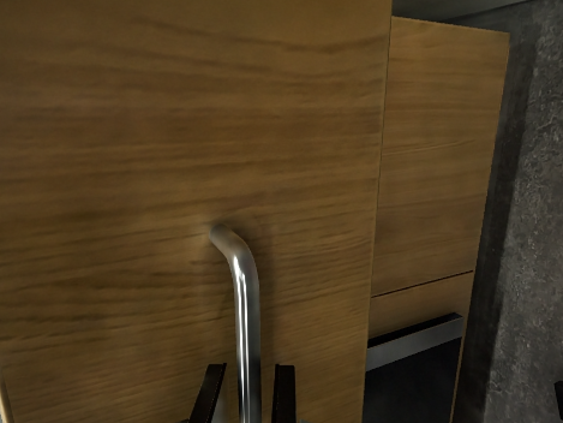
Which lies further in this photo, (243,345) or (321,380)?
(321,380)

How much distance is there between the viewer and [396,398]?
743 mm

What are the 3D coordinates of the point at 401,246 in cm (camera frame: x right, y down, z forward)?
(21.5, 6.4, 69.1)

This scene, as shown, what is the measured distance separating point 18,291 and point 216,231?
0.207 feet

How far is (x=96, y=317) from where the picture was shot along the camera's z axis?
0.439ft

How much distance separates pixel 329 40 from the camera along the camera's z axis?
148mm

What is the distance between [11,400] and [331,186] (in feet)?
0.445

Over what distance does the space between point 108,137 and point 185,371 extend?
0.304 ft

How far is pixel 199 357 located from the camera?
0.155m

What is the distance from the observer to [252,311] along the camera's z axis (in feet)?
0.404

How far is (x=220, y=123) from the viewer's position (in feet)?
0.449

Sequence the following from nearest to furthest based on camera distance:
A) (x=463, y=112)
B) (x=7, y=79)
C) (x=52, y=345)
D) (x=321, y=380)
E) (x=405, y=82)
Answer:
(x=7, y=79)
(x=52, y=345)
(x=321, y=380)
(x=405, y=82)
(x=463, y=112)

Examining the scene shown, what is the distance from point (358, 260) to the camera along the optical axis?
0.589 feet

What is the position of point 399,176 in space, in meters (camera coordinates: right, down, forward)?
(0.197, -0.059, 0.650)

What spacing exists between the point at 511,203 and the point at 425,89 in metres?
0.381

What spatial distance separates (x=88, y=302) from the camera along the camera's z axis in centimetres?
13.1

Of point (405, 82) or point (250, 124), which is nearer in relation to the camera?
point (250, 124)

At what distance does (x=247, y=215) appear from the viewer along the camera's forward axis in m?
0.150

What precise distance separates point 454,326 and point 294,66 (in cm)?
77.1

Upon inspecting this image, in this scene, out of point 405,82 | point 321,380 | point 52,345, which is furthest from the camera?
point 405,82

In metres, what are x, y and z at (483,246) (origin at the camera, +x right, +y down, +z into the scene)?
(0.478, 0.084, 0.910)

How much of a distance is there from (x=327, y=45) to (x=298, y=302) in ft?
0.344
